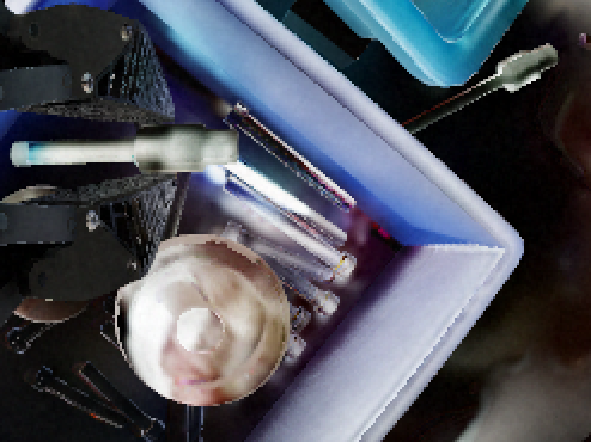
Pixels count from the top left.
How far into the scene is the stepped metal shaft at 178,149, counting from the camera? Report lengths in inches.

7.5in

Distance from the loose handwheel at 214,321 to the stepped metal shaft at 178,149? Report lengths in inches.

2.7in

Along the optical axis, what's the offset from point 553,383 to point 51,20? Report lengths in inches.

-7.0in

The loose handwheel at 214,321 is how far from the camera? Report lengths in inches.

8.4in

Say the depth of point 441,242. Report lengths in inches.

9.2in

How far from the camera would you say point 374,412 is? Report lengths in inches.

7.8in

